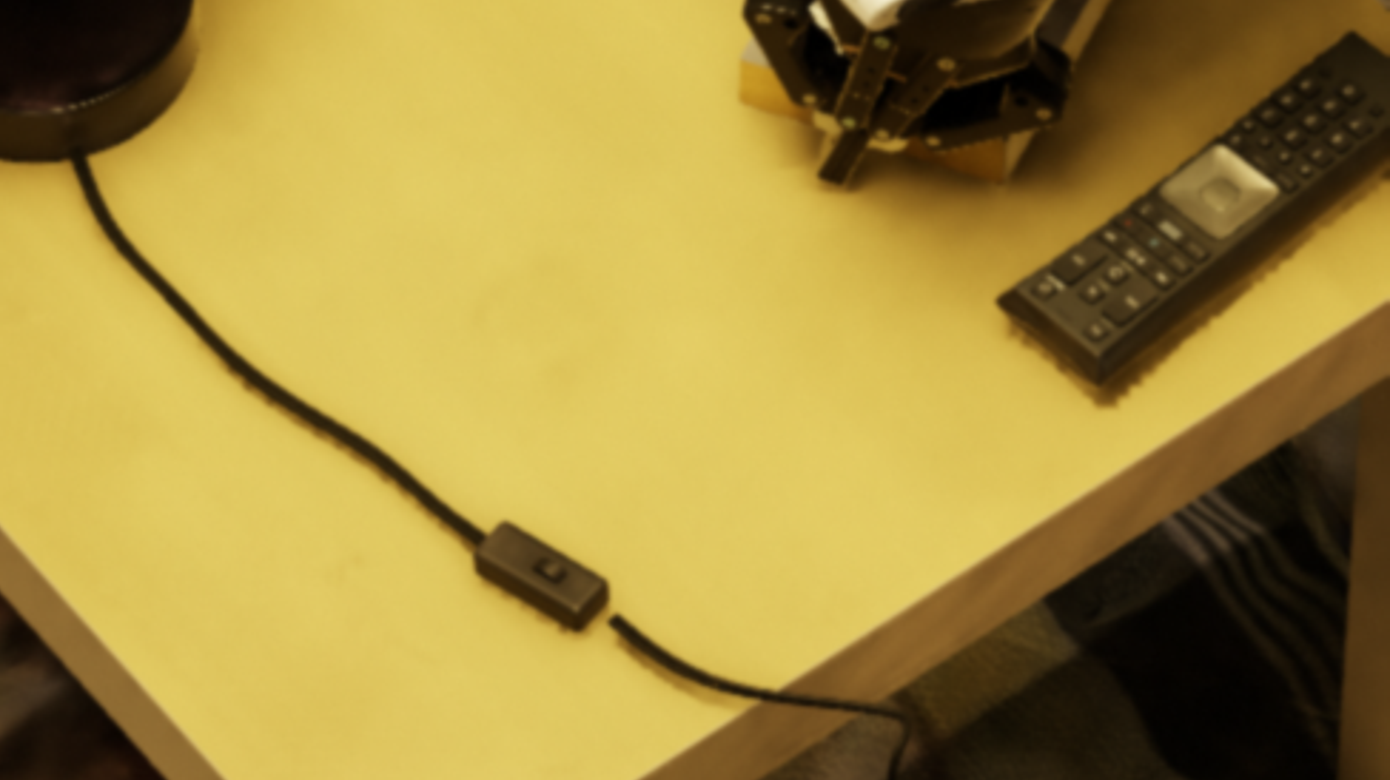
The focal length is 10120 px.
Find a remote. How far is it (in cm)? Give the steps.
Position in the image: (1086, 297)
Endpoints: (1180, 165), (1258, 268)
Apparent size = √((1258 - 1180)² + (268 - 165)²) = 129 px
True size ≈ 4.8 cm
Depth = focal length × true size / apparent size = 10120 × 4.8 / 129 = 376.6 cm
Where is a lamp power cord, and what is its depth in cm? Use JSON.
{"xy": [519, 567], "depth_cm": 365.9}
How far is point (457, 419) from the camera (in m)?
3.721
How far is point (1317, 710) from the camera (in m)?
4.106
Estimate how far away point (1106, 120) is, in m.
3.781
